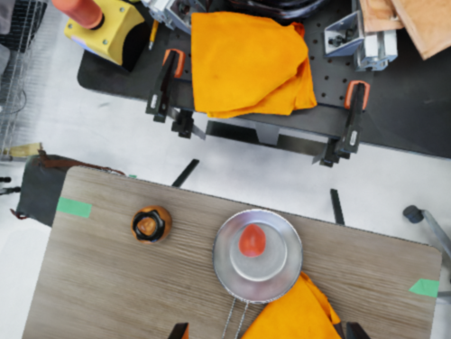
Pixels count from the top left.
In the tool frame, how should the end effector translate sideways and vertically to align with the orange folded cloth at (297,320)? Right by 0.056 m, then down by 0.114 m
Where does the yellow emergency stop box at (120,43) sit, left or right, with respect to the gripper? Left
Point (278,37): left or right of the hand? Right
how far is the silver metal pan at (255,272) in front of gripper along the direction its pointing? Approximately 0.231 m
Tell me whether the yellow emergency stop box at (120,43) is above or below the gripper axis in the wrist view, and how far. Up by 0.281 m
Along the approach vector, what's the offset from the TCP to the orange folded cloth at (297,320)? Approximately 0.220 m
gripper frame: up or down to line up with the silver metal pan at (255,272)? Down
